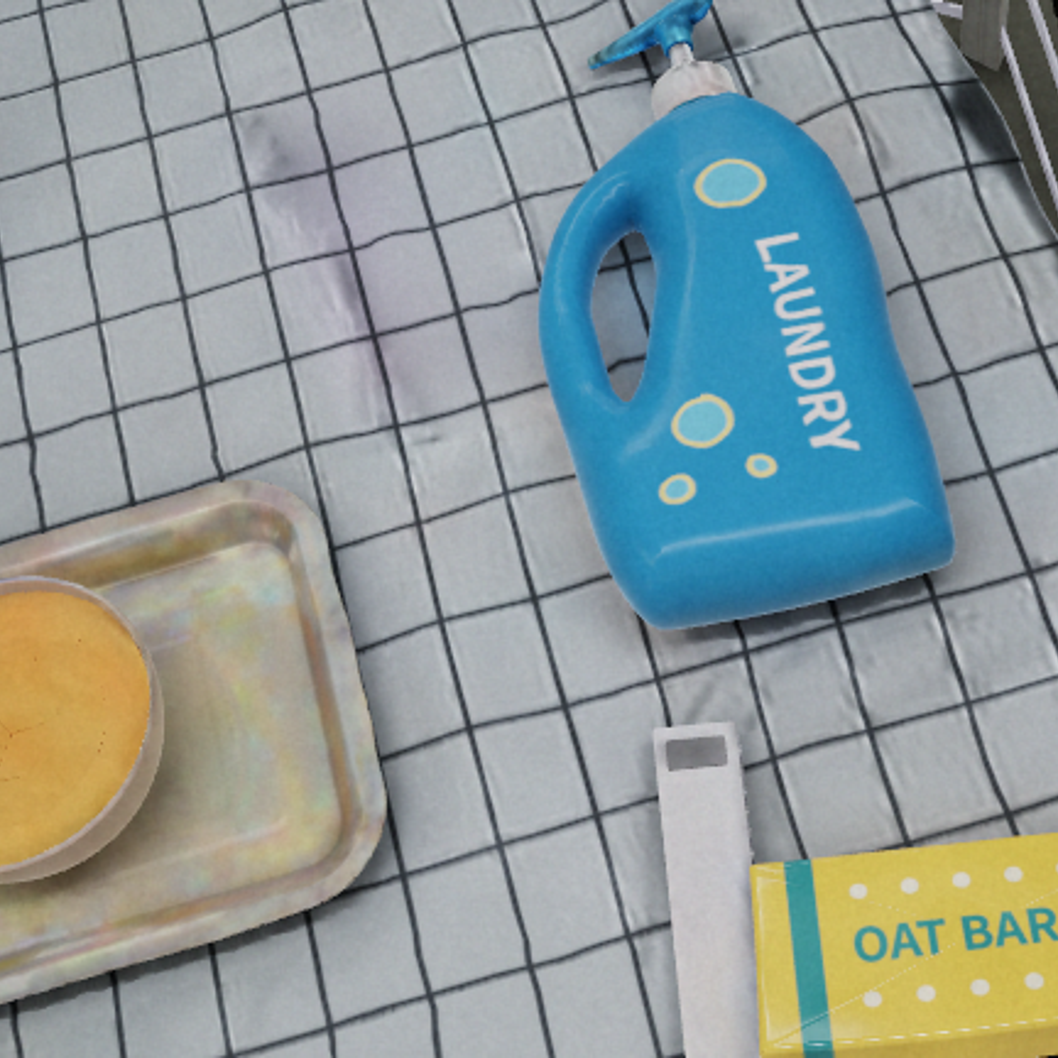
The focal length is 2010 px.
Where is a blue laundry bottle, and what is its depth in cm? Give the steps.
Pixel: (804, 405)
Opposite edges: (556, 411), (888, 312)
Size in pixels = √((888 − 556)² + (411 − 312)²) = 346 px
Real size ≈ 13.5 cm
Depth = focal length × real size / size in pixels = 2010 × 13.5 / 346 = 78.4 cm
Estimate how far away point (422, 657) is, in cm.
78.8
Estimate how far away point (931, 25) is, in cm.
90.9
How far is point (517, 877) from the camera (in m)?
0.746
